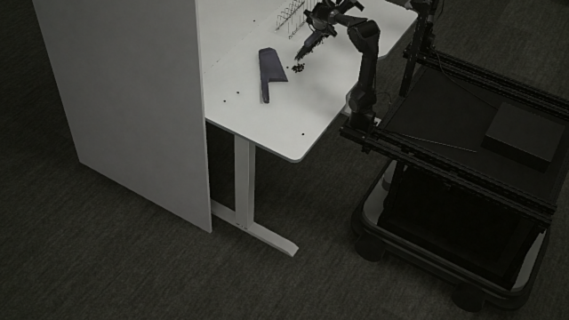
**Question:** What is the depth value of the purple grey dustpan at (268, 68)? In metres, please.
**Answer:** 2.68 meters

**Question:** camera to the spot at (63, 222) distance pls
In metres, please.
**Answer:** 2.98 meters

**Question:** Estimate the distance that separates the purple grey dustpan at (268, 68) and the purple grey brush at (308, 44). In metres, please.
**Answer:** 0.25 meters

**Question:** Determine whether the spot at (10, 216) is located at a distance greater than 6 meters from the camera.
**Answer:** Nope

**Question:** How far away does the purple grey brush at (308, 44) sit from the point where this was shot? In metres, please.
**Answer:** 2.50 meters

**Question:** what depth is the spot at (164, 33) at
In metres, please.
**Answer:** 2.19 meters

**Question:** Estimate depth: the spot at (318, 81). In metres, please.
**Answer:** 2.65 meters

